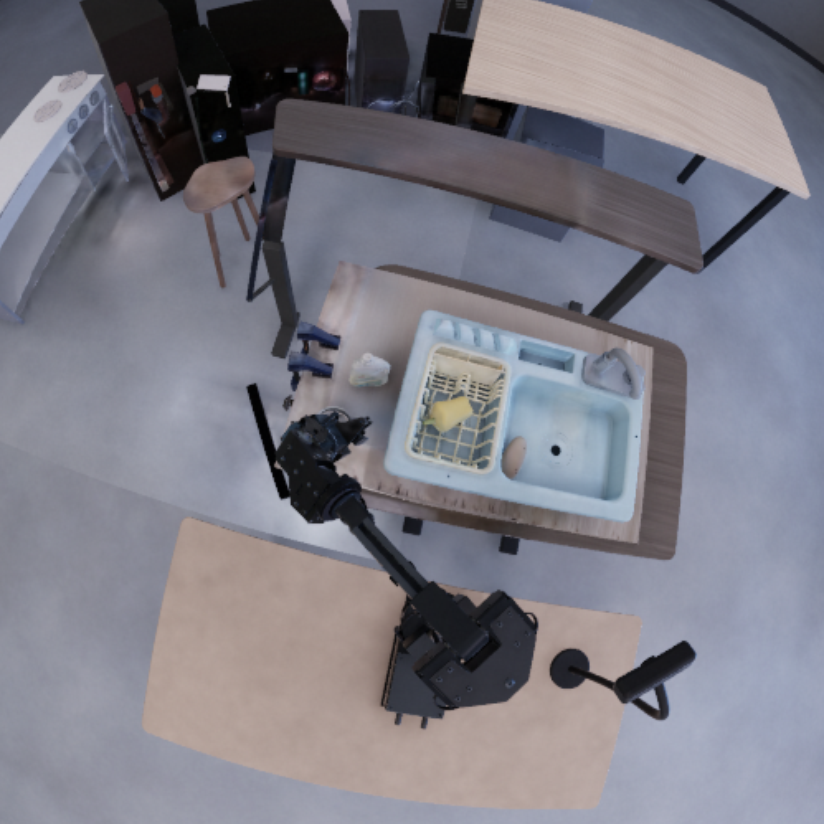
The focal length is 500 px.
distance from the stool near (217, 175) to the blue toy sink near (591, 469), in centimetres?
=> about 122.1 cm
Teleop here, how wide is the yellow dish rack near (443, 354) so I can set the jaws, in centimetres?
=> about 13.1 cm
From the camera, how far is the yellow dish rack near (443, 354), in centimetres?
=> about 77.4 cm
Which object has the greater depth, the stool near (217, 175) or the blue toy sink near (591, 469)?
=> the stool
